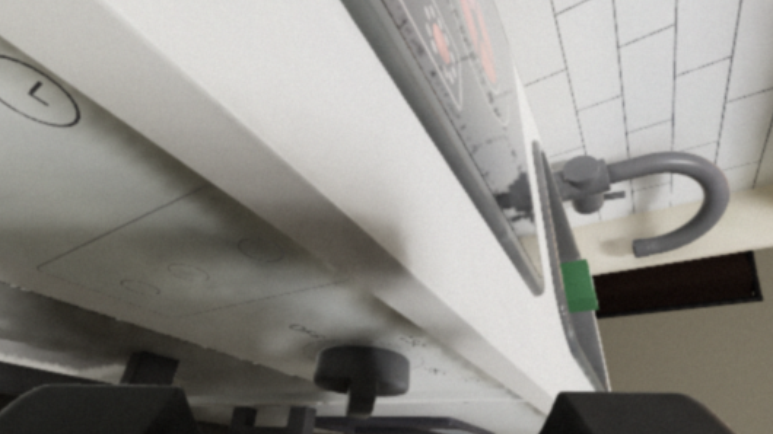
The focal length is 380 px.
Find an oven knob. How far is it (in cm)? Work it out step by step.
Location: (368, 363)
Edges: (313, 382), (409, 382)
Span in the image = 409 − 313 = 96 px
True span ≈ 3.8 cm
Depth = focal length × true span / span in the image = 380 × 3.8 / 96 = 15.0 cm
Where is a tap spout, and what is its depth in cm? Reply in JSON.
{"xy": [652, 162], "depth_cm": 35.1}
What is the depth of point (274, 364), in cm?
18.8
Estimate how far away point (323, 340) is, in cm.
14.4
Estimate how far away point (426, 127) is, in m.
0.09
